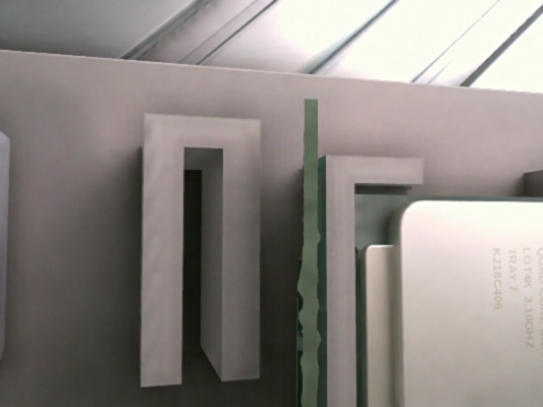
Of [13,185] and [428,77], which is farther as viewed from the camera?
[428,77]

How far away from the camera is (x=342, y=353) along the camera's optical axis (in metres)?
0.088

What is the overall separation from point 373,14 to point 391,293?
0.198ft

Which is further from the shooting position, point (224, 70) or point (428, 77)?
point (428, 77)

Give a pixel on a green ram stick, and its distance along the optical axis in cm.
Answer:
[313, 216], 6.4 cm

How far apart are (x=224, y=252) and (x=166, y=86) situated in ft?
0.125

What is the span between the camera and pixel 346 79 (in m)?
0.105

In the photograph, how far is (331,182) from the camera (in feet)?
0.294

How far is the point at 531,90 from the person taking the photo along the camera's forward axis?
0.405 feet

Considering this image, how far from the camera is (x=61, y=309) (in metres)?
0.092

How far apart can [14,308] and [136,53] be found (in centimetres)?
5.0

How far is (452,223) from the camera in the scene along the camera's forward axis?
0.299 ft

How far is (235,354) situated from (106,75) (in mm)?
53

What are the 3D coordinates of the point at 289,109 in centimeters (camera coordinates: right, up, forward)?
(0.3, 1.7, 10.2)

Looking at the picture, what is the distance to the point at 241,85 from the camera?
101 millimetres

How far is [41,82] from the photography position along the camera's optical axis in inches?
3.65

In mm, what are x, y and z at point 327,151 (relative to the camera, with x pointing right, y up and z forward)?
(10, 10, 104)
